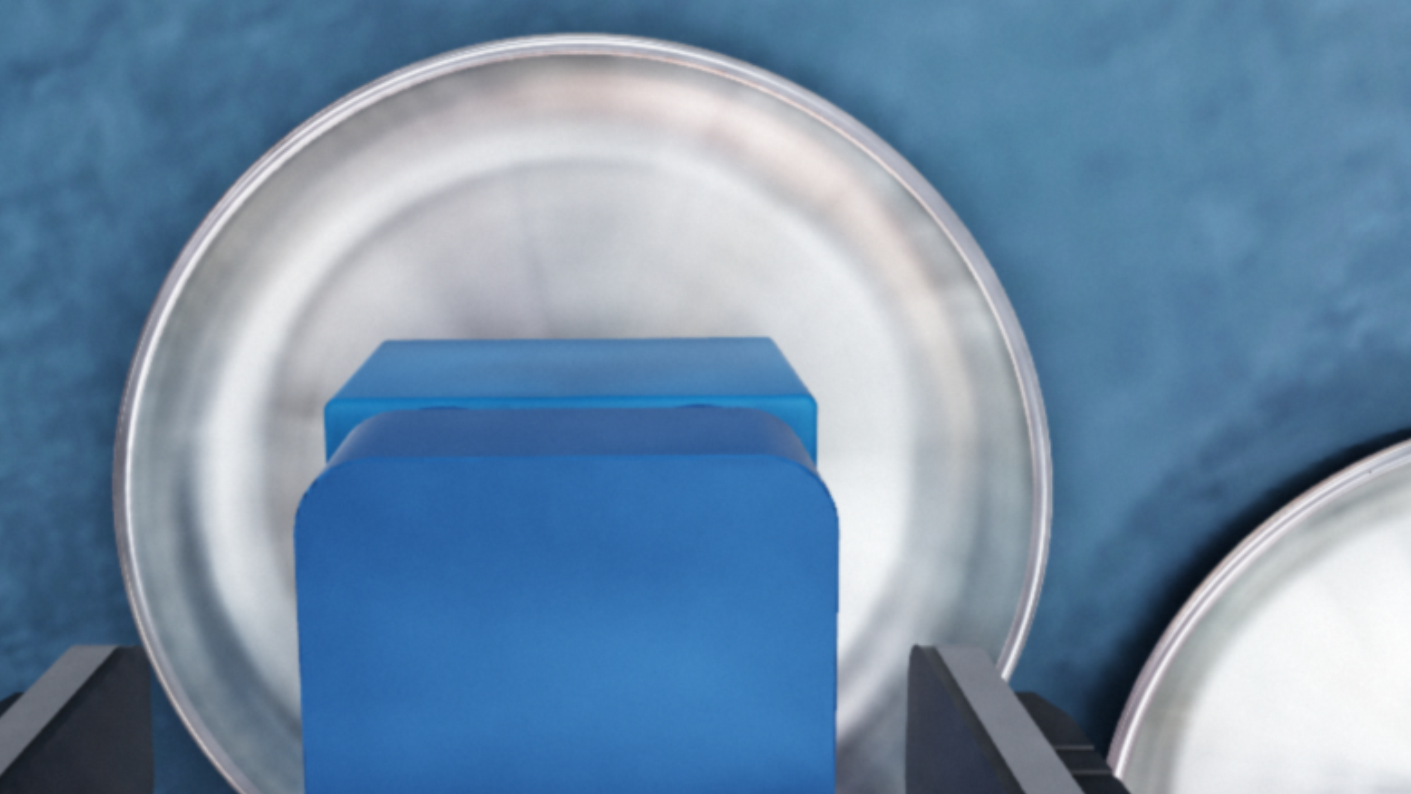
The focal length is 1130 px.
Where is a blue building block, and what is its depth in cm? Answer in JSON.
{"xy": [558, 571], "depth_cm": 12.4}
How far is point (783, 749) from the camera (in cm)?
12.7
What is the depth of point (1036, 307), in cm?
18.0
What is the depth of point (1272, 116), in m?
0.177
